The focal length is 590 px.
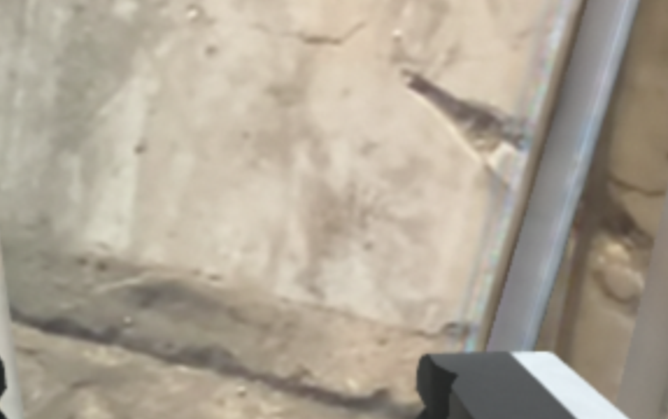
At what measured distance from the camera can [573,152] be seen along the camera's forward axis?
27.5 cm

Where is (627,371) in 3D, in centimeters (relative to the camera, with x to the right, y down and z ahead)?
(12.4, 7.0, 28.3)

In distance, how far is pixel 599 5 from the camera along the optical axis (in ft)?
0.93

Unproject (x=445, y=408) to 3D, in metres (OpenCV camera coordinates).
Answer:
(0.012, 0.022, 0.068)

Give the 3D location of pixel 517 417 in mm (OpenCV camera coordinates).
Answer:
(17, 19, 59)

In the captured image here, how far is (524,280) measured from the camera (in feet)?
0.95

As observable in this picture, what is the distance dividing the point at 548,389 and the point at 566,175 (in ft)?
0.75

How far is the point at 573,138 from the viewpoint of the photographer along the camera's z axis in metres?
0.28

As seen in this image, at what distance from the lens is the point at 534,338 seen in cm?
27.8

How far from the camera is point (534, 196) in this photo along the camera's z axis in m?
0.30

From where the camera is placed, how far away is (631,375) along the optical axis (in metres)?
0.28

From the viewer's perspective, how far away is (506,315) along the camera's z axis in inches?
11.79

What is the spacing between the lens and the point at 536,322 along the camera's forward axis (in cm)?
27.7
